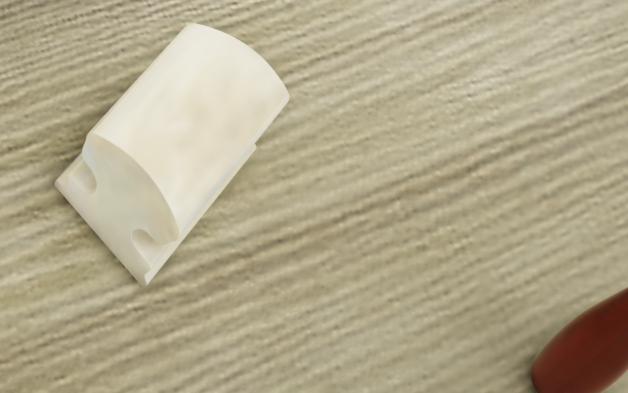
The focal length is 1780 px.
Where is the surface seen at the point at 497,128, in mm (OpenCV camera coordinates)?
(51, -19, 495)

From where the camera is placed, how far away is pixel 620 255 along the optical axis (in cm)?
48.8

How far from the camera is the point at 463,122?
49.1cm

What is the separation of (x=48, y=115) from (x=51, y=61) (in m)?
0.016

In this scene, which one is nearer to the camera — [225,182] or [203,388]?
[203,388]

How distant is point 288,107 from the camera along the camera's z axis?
0.468 m

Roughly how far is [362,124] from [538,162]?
5.4 cm

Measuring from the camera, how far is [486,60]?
0.507 meters

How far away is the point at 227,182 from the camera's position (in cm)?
44.4

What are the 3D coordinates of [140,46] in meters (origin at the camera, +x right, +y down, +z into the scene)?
(-0.045, -0.039, 0.458)

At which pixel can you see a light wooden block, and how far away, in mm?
(177, 145), 409 mm

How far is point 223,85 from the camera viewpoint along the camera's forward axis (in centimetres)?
42.3

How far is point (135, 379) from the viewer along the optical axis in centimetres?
40.7

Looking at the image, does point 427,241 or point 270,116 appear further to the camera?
point 427,241

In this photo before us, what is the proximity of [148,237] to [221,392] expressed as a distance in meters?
0.040

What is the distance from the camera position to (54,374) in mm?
399

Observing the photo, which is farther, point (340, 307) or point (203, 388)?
point (340, 307)

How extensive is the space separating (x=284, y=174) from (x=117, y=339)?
0.231 ft
